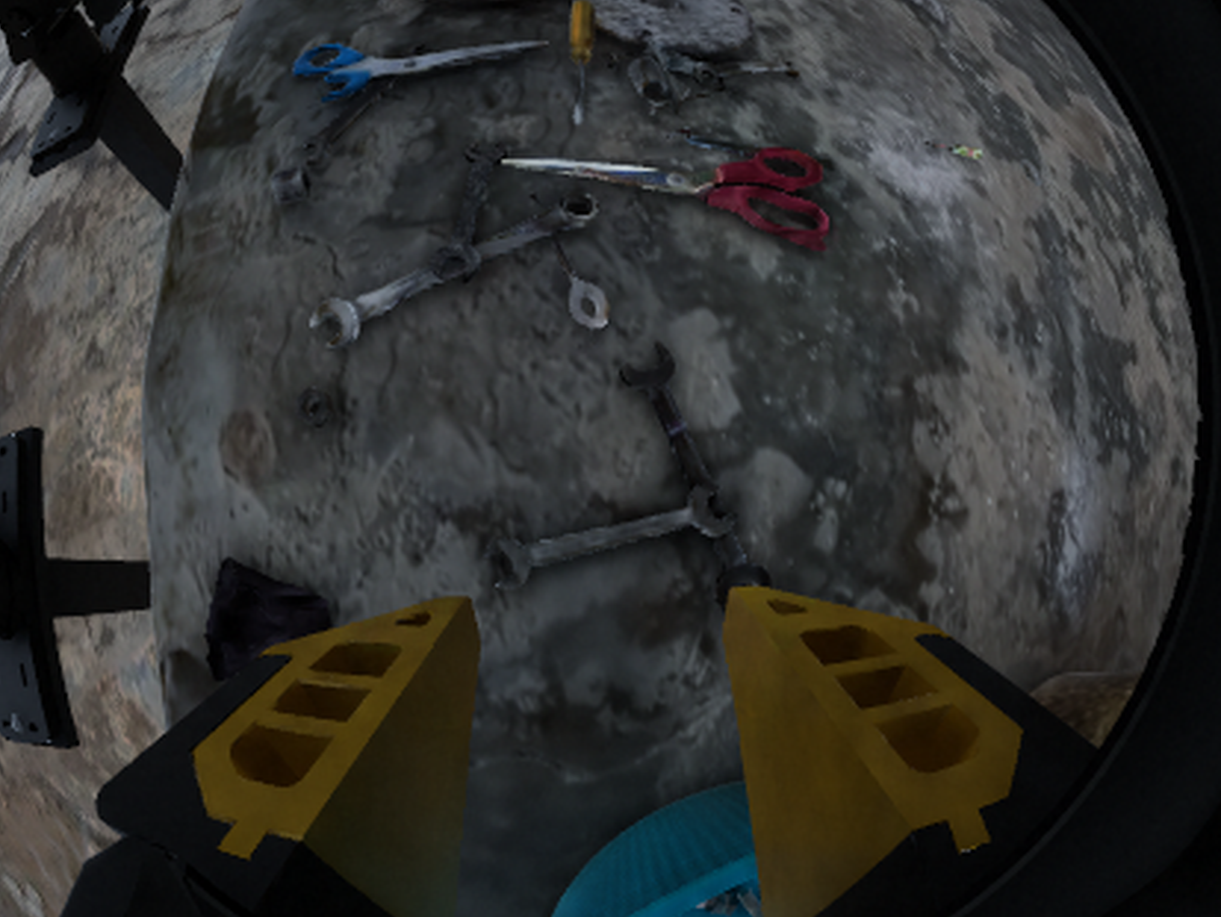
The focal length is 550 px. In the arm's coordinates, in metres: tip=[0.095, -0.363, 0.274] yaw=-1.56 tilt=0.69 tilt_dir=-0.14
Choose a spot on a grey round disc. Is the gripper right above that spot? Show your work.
Grey round disc: pixel (685, 22)
Where the gripper would land: (554, 572)
Offset right in the picture: about 0.110 m
Offset up in the picture: about 0.400 m
Picture right, in the arm's axes = (cos(yaw), sin(yaw)) = (cos(-1.56), sin(-1.56)) = (0.011, -1.000)
Picture up, in the arm's axes = (-sin(yaw), cos(yaw)) = (1.000, 0.011)
Move = offset right * picture right + offset up * picture up = 0.110 * (0.011, -1.000) + 0.400 * (1.000, 0.011) = (0.401, -0.106) m
New position = tip + move = (0.095, -0.363) + (0.401, -0.106) = (0.496, -0.469) m
Length of the move = sqrt(0.401^2 + (-0.106)^2) = 0.415 m
Lined up (within 0.02 m)? 0.415 >= 0.02, so no
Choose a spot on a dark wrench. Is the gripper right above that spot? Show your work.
Dark wrench: pixel (682, 452)
Where the gripper would land: (554, 572)
Offset right in the picture: about 0.068 m
Offset up in the picture: about 0.058 m
Picture right, in the arm's axes = (cos(yaw), sin(yaw)) = (cos(-1.56), sin(-1.56)) = (0.011, -1.000)
Picture up, in the arm's axes = (-sin(yaw), cos(yaw)) = (1.000, 0.011)
Move = offset right * picture right + offset up * picture up = 0.068 * (0.011, -1.000) + 0.058 * (1.000, 0.011) = (0.059, -0.067) m
New position = tip + move = (0.095, -0.363) + (0.059, -0.067) = (0.154, -0.430) m
Length of the move = sqrt(0.059^2 + (-0.067)^2) = 0.089 m
Lined up (within 0.02 m)? 0.089 >= 0.02, so no
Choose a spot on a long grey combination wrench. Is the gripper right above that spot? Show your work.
Long grey combination wrench: pixel (364, 311)
Where the gripper would land: (554, 572)
Offset right in the picture: about -0.100 m
Offset up in the picture: about 0.140 m
Picture right, in the arm's axes = (cos(yaw), sin(yaw)) = (cos(-1.56), sin(-1.56)) = (0.011, -1.000)
Picture up, in the arm's axes = (-sin(yaw), cos(yaw)) = (1.000, 0.011)
Move = offset right * picture right + offset up * picture up = -0.100 * (0.011, -1.000) + 0.140 * (1.000, 0.011) = (0.139, 0.102) m
New position = tip + move = (0.095, -0.363) + (0.139, 0.102) = (0.234, -0.261) m
Length of the move = sqrt(0.139^2 + 0.102^2) = 0.172 m
Lined up (within 0.02 m)? 0.172 >= 0.02, so no
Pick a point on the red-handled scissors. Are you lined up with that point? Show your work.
Red-handled scissors: pixel (585, 166)
Where the gripper would land: (554, 572)
Offset right in the picture: about 0.025 m
Offset up in the picture: about 0.237 m
Picture right, in the arm's axes = (cos(yaw), sin(yaw)) = (cos(-1.56), sin(-1.56)) = (0.011, -1.000)
Picture up, in the arm's axes = (-sin(yaw), cos(yaw)) = (1.000, 0.011)
Move = offset right * picture right + offset up * picture up = 0.025 * (0.011, -1.000) + 0.237 * (1.000, 0.011) = (0.237, -0.022) m
New position = tip + move = (0.095, -0.363) + (0.237, -0.022) = (0.332, -0.385) m
Length of the move = sqrt(0.237^2 + (-0.022)^2) = 0.238 m
Lined up (within 0.02 m)? 0.238 >= 0.02, so no
